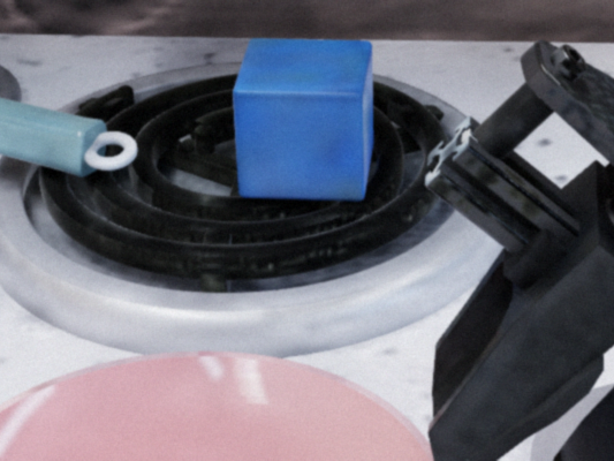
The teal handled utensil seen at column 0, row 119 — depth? Somewhere near 45.1 centimeters.
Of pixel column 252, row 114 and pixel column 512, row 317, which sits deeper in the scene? The more distant is pixel column 252, row 114.
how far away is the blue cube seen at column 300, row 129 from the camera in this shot It's 42.8 centimeters away.
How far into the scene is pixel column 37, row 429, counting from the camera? The depth is 35.5 centimeters.
